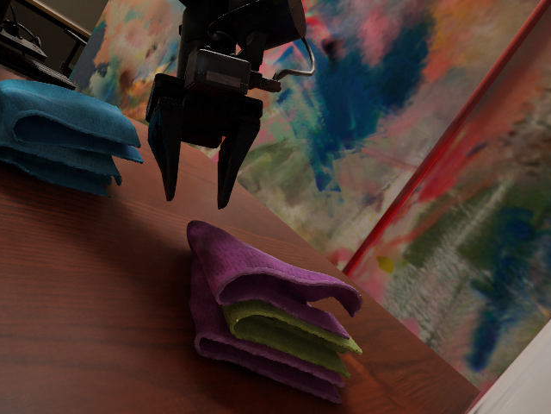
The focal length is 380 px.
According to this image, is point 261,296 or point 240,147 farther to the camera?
point 240,147

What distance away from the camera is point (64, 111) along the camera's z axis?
1.091 feet

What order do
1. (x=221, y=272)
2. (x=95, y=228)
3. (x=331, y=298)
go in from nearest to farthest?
(x=221, y=272) → (x=95, y=228) → (x=331, y=298)

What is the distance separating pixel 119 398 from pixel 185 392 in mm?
41

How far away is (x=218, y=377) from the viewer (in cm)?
24.3

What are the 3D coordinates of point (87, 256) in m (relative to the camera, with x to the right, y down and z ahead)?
(-0.136, 0.036, 0.272)

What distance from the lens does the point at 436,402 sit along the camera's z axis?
43.5 cm

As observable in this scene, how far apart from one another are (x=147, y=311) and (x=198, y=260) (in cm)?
11.1

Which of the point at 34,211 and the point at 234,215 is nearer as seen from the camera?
the point at 34,211

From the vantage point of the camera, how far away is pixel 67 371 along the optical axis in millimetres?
179

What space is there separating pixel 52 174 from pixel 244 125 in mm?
186

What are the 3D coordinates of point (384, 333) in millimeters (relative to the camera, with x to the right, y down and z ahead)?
(153, 178, 549)

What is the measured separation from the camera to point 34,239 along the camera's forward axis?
0.25 meters

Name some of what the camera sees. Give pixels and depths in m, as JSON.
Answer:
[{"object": "purple cloth", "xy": [233, 277], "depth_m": 0.243}, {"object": "blue cloth", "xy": [53, 107], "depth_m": 0.325}, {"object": "folded green cloth", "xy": [291, 331], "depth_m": 0.300}]

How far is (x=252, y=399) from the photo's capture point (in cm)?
24.4

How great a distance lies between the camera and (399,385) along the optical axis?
412 millimetres

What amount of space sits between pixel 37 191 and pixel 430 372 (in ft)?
1.66

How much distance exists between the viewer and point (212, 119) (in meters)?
0.35
